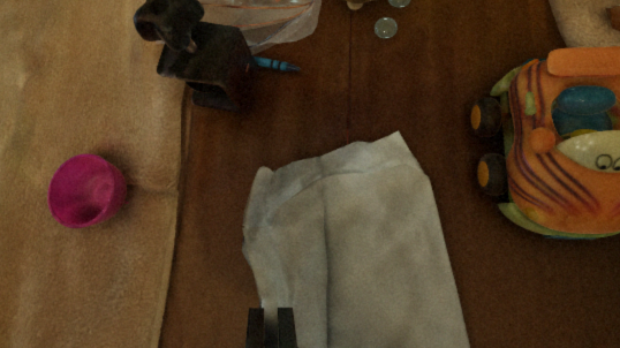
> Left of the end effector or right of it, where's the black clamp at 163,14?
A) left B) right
A)
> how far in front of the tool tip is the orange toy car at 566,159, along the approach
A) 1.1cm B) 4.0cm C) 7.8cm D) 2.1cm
B)
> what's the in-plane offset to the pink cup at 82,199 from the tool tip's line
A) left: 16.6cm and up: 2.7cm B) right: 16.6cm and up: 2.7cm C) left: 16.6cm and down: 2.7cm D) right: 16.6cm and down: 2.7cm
A)
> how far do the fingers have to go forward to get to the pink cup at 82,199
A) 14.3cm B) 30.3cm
A)
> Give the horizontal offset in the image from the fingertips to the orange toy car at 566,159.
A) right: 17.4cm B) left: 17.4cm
A)
